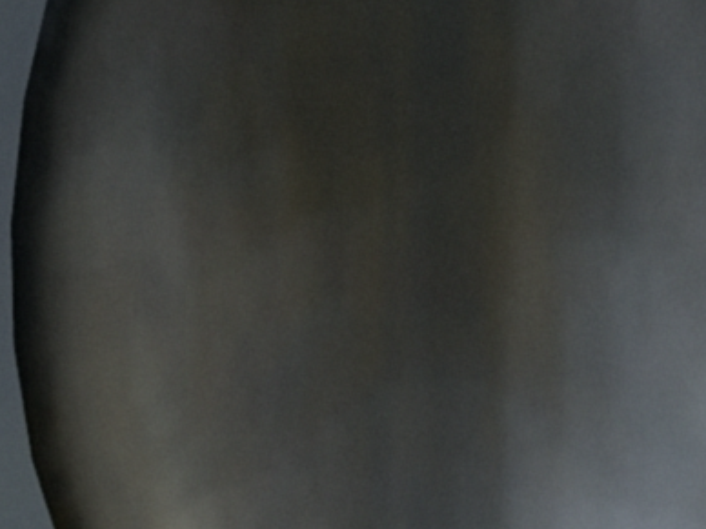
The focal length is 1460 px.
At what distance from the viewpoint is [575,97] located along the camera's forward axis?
7.4cm

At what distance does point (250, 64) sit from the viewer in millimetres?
74

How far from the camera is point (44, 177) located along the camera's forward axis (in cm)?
7.2

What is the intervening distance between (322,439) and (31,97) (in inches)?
0.93

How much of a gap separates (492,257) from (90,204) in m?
0.021

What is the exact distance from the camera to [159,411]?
0.253 ft

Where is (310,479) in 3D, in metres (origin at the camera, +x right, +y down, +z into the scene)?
(-0.002, 0.012, 0.079)

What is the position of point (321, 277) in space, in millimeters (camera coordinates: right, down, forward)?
(-2, 1, 78)

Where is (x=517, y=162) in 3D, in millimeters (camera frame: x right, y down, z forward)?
(9, -5, 76)

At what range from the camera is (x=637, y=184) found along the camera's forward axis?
0.245 feet

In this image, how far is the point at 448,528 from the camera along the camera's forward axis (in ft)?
0.262

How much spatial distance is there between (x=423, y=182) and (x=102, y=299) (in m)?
0.018

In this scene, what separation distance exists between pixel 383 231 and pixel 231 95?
1.1 cm

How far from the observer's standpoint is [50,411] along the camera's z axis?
7.5 cm

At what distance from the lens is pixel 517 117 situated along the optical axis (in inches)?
2.96

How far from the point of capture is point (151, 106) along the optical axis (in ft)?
0.242
